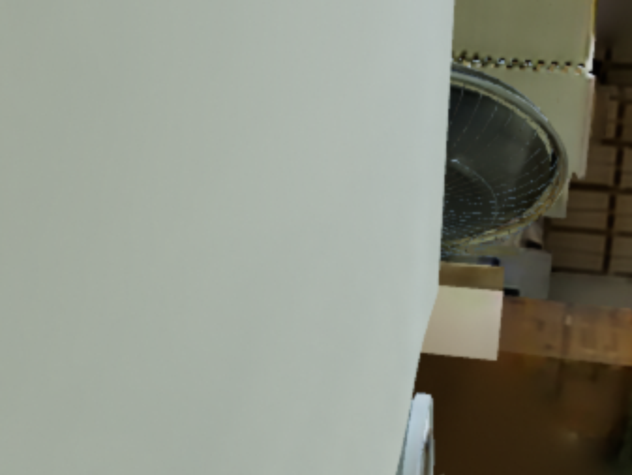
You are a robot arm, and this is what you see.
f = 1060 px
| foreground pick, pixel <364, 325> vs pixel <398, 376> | pixel <364, 325> |
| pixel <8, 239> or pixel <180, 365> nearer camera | pixel <8, 239> |
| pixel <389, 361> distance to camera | 29.0 cm |
